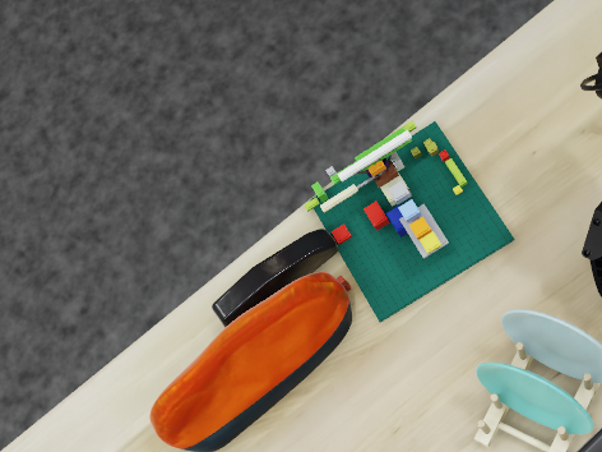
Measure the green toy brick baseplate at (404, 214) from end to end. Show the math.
True size ≈ 16.0 cm
Opposite edges: (341, 256), (470, 172)
Size in pixels = √((470 - 341)² + (256 - 172)²) = 154 px
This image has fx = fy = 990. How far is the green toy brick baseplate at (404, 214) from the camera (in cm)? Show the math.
Depth = focal length · true size / size in pixels = 990 · 16.0 / 154 = 102.9 cm
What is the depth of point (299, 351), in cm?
97.5
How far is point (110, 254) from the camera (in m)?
2.12
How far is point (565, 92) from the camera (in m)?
1.03
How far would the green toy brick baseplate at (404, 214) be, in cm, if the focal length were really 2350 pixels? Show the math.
Depth = focal length · true size / size in pixels = 2350 · 16.0 / 154 = 244.2 cm
